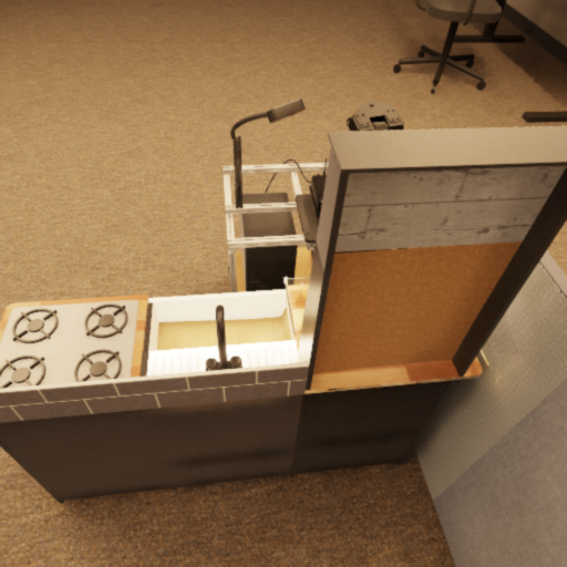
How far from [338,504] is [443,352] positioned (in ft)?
1.970

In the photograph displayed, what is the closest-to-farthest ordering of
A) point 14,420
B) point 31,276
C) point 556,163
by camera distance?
point 556,163
point 14,420
point 31,276

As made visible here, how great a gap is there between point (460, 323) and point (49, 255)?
166.2 centimetres

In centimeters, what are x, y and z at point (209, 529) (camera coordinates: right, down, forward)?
(-19.9, 66.5, 121.7)

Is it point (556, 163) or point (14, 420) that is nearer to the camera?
point (556, 163)

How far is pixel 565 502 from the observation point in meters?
0.813

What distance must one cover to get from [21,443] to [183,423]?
0.339 metres

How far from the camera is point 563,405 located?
2.654 ft

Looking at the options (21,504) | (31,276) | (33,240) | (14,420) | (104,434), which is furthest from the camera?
(33,240)

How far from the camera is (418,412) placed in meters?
1.093

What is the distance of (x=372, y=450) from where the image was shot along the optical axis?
1241mm

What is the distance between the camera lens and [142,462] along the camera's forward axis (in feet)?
3.630

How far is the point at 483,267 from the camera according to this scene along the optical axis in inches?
30.14

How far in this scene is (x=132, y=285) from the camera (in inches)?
70.35

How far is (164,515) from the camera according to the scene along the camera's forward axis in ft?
4.054

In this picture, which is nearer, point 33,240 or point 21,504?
point 21,504

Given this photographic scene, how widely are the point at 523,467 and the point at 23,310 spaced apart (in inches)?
44.23

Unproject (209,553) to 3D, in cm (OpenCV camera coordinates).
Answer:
(-19.3, 70.6, 118.0)

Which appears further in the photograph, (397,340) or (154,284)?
(154,284)

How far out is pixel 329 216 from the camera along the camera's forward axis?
604 millimetres

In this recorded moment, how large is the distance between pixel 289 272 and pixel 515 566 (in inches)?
36.50

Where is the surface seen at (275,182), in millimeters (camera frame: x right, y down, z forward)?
(-42, -515, 2293)

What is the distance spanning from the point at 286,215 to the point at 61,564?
112.9 cm
